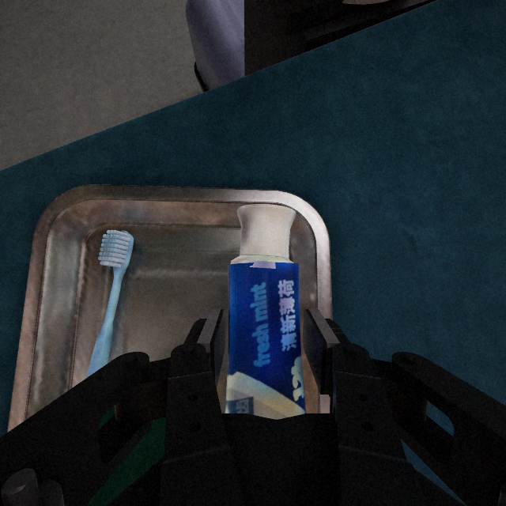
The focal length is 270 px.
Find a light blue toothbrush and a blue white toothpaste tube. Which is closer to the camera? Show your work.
Light blue toothbrush: at (120, 261), depth ≈ 17.0 cm
Blue white toothpaste tube: at (262, 297), depth ≈ 12.2 cm
Compare the depths: 12.2 < 17.0
Closer: blue white toothpaste tube
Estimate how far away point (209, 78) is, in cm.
72.8
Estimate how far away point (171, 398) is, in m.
0.064
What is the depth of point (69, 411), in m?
0.067
